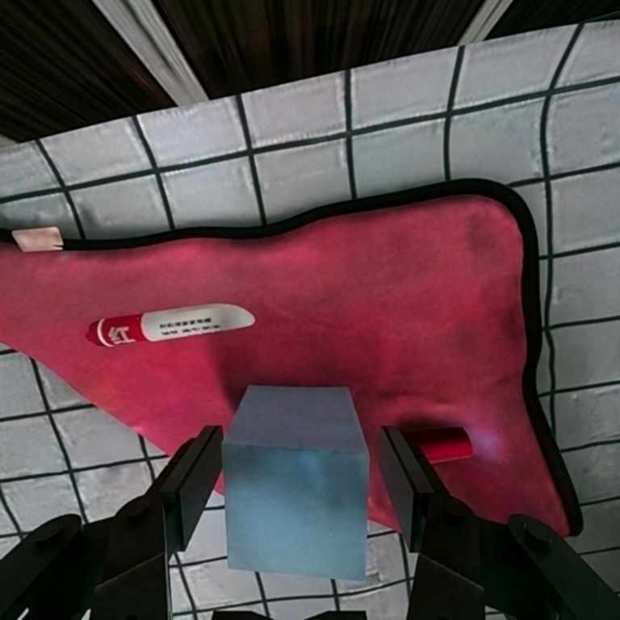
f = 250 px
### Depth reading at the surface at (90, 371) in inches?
5.0 inches.

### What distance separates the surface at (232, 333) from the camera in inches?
4.6 inches.

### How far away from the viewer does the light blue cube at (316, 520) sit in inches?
3.5 inches.

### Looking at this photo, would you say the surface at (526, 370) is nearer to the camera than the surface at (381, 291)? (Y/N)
N.

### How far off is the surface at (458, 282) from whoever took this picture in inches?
4.7 inches.

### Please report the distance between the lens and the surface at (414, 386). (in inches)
5.2 inches.

